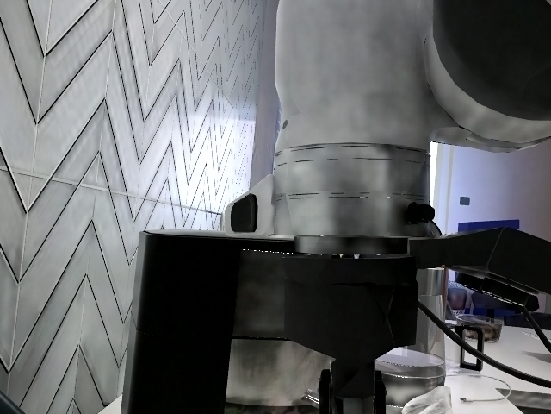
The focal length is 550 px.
> Estimate the true distance between the spot at pixel <517, 330> and the spot at pixel <292, 10>. (in m)
Just about 1.880 m.
> Find the distance between the spot at pixel <96, 173> and the camera. (in m)
Roughly 0.669 m.
> Order the spot at pixel <517, 330> and the spot at pixel <394, 197> by distance to the camera: which is closest?
The spot at pixel <394, 197> sits closer.
